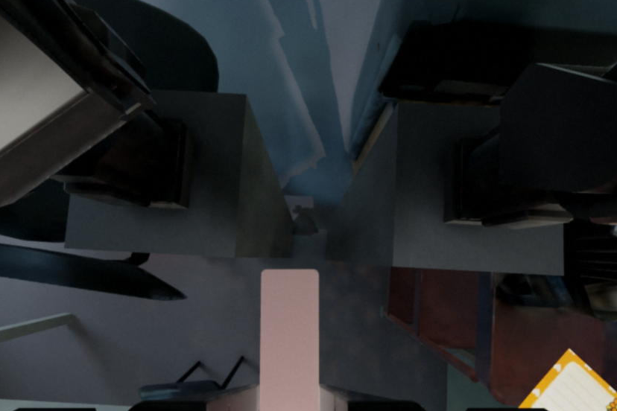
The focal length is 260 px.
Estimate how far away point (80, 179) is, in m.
0.142
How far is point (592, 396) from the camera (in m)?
0.203
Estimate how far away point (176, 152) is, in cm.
19.3
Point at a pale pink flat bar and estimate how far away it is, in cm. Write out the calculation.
Pixel: (295, 380)
Edges: (260, 367), (318, 367)
Apparent span = 318 - 260 = 58 px
True span ≈ 3.5 cm
Depth = focal length · true span / apparent span = 260 · 3.5 / 58 = 15.7 cm
